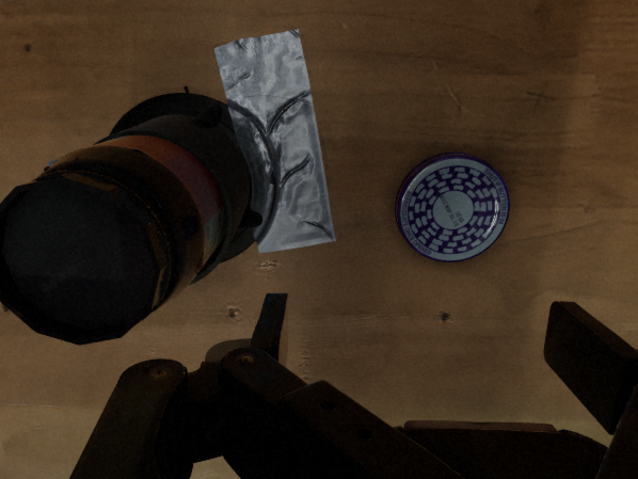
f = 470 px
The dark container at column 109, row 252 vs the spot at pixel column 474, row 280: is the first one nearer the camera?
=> Yes.
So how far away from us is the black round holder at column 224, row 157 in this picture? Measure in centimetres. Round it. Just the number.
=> 24
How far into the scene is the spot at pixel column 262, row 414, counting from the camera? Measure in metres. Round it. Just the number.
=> 0.09
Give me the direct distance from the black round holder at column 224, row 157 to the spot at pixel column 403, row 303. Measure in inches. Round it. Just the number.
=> 6
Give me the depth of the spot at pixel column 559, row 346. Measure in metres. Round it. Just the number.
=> 0.15
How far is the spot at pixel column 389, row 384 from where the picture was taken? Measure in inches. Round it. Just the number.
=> 13
